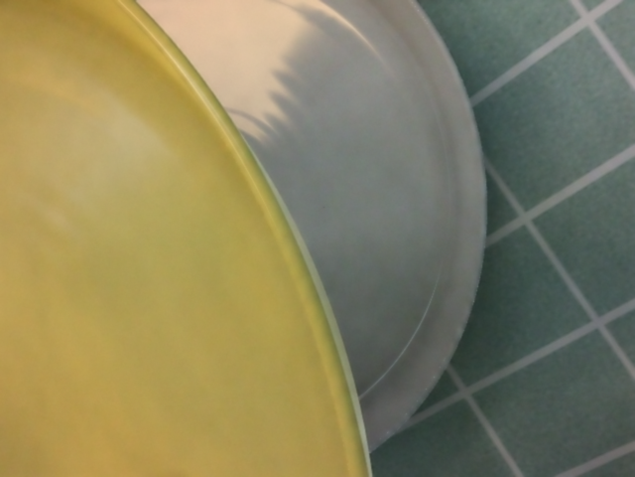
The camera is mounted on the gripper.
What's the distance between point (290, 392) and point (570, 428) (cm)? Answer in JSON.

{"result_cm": 15.9}

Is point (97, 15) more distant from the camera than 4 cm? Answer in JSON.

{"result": true}

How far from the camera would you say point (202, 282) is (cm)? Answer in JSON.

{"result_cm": 10.2}

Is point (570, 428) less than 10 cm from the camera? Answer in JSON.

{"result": false}

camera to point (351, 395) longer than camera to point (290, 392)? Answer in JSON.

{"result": false}

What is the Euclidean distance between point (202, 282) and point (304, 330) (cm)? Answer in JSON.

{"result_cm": 1.9}

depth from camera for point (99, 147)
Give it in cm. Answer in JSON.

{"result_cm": 11.0}

